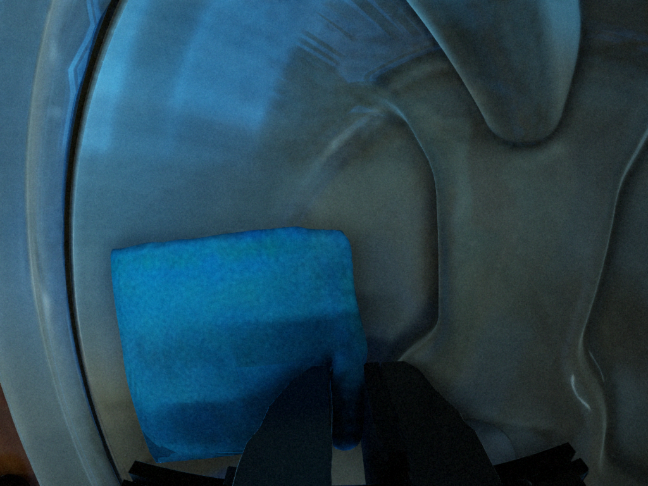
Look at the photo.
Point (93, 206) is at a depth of 8 cm.
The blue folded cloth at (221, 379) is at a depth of 8 cm.
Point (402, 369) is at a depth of 8 cm.
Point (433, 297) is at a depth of 10 cm.
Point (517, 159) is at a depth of 6 cm.
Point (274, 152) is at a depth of 10 cm.
